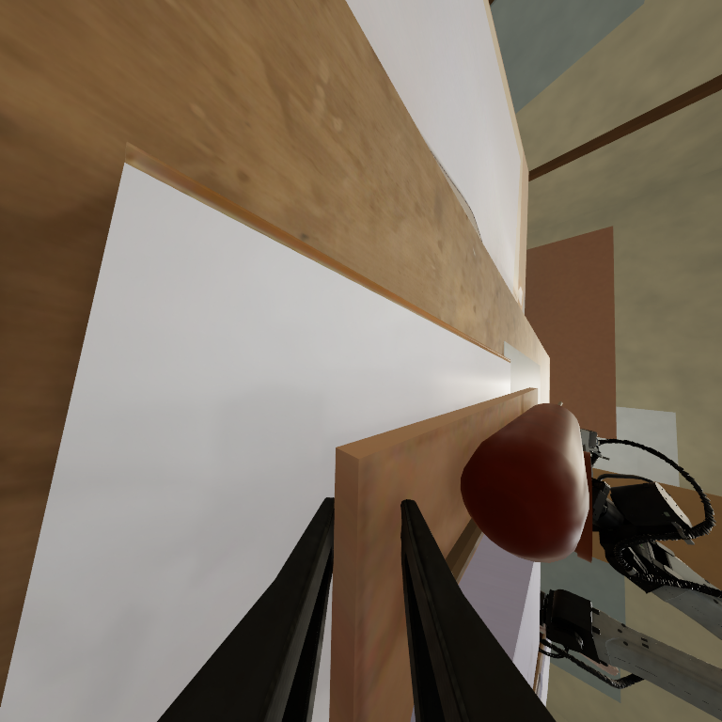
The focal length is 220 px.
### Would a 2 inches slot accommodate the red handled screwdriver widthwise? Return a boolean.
false

